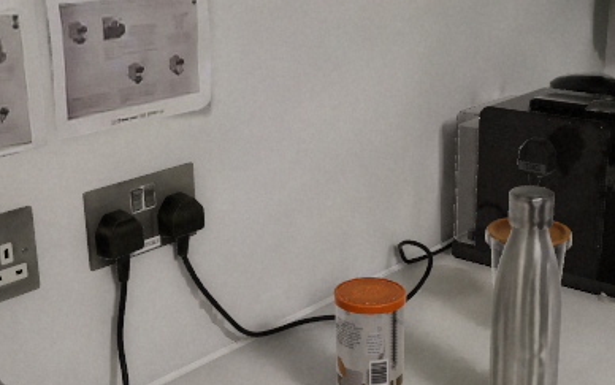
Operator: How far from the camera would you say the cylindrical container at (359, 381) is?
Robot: 982 mm or so.
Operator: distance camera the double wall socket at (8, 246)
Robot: The depth is 899 mm.
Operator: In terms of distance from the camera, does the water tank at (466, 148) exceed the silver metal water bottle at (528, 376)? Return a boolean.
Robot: true
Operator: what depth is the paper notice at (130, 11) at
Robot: Somewhere near 949 mm.
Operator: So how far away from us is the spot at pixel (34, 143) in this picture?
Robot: It's roughly 900 mm from the lens.
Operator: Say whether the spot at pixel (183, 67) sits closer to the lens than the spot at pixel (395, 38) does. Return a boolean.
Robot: true
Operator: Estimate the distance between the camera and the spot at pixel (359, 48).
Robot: About 1237 mm from the camera.
